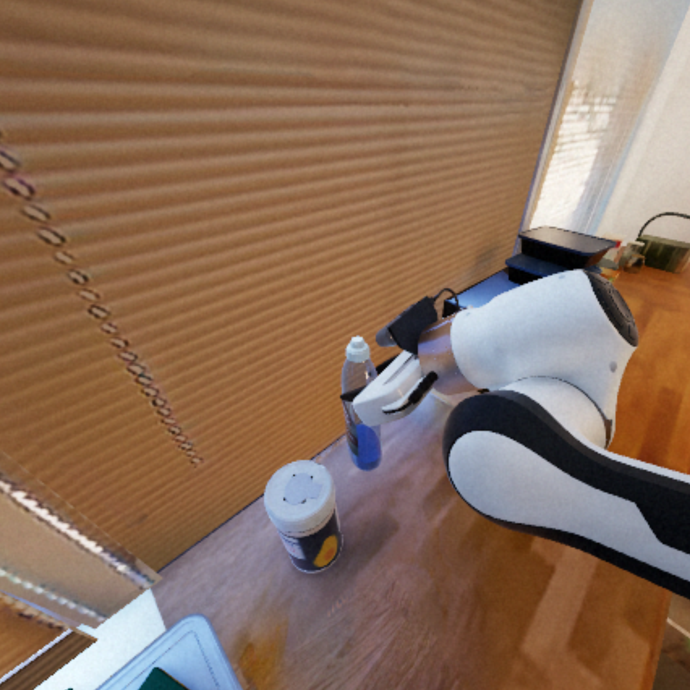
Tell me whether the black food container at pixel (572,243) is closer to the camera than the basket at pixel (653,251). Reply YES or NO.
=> YES.
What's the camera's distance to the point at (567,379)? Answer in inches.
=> 9.5
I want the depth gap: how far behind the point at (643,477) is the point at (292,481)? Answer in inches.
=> 13.3
